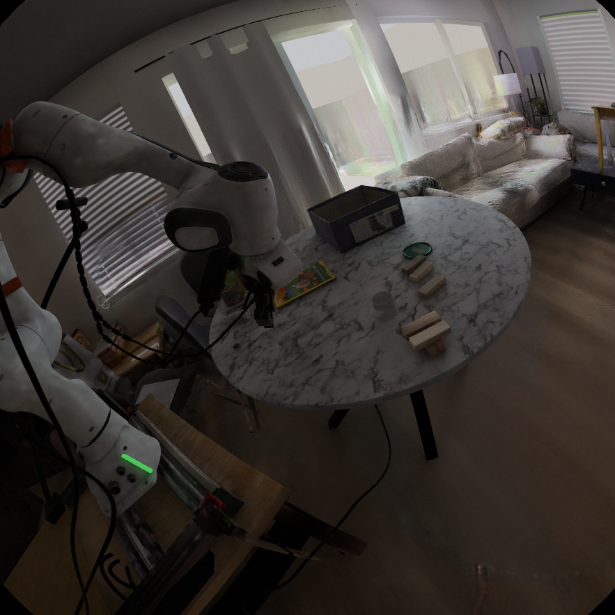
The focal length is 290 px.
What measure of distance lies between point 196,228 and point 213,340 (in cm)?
52.8

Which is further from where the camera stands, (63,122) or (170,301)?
(170,301)

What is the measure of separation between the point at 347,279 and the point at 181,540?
0.737m

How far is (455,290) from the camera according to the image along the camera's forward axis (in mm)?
580

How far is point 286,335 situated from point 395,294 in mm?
283

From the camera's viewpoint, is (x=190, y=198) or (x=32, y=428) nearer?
(x=190, y=198)

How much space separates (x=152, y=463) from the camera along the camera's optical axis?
1.524 ft

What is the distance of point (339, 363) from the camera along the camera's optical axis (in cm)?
56.1

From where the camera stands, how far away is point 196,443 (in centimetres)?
56.6

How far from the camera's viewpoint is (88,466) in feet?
1.283

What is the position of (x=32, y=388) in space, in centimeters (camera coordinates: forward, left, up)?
(27.8, 41.4, -12.4)

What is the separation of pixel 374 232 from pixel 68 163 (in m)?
0.874

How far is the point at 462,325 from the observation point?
1.636 ft

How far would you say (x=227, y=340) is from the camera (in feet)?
2.646

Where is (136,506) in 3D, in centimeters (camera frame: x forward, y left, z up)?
(45.4, 38.4, -44.7)

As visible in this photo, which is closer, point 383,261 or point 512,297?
point 512,297

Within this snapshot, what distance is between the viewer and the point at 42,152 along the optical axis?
23.1 cm
